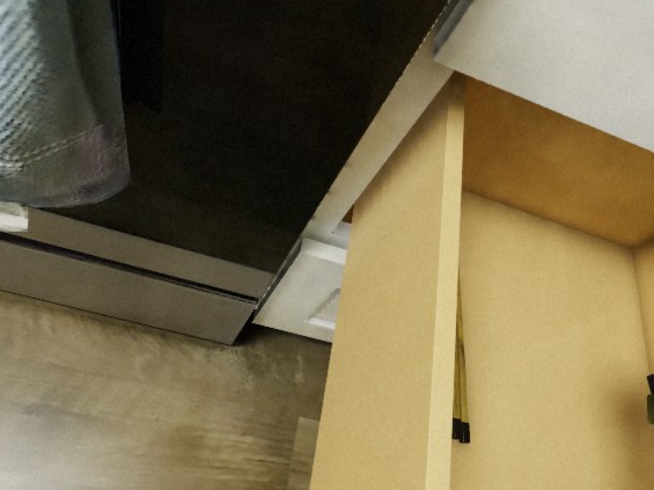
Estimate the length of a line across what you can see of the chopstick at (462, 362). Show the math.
Physical span ≈ 13.3 cm
Opposite edges: (461, 302), (464, 443)
Span in pixels = sqrt((464 - 461)^2 + (443 - 302)^2) = 141 px
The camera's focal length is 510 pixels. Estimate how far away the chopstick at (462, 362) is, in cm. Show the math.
Distance from the camera = focal length * physical span / span in pixels = 510 * 13.3 / 141 = 48.1 cm
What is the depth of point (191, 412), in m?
0.83
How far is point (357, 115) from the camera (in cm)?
34.6
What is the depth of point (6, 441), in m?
0.73
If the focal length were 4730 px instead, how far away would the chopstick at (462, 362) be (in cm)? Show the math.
Distance from the camera = focal length * physical span / span in pixels = 4730 * 13.3 / 141 = 446.2 cm
